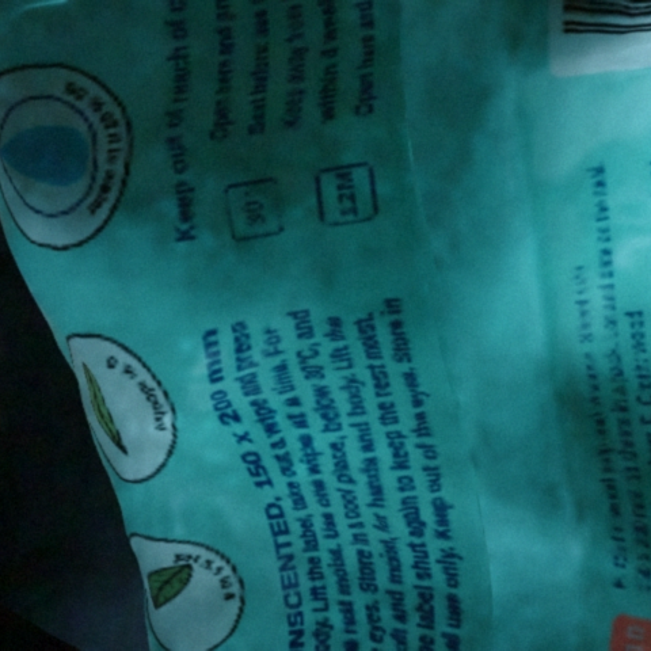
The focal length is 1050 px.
[request] how far to strafe and how far to raise or lower to aim at the spot at <137, 640>
[reply] 4.2 centimetres left; 3.2 centimetres down
[request] Please say whether the spot at <68, 596> lies to the right of the robot's hand.
[reply] nope
[request] Is the robot's tool lined up with the spot at <79, 440>, allowing 3 centimetres of error?
[reply] nope
